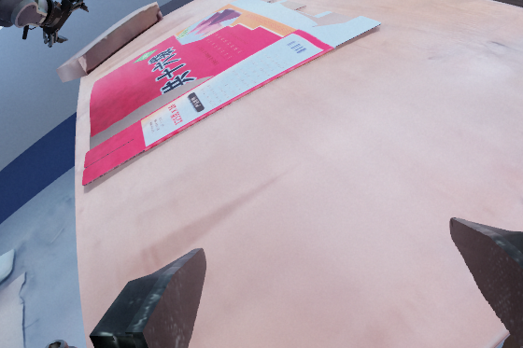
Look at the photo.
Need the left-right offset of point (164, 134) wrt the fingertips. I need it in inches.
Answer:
left: 6 in
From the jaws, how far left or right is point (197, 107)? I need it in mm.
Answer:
left: 125 mm
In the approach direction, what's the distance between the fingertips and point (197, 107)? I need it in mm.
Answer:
320 mm
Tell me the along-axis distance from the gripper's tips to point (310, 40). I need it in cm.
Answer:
37 cm
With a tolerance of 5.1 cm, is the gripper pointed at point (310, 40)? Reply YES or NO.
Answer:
NO
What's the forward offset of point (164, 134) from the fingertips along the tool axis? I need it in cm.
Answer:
29 cm
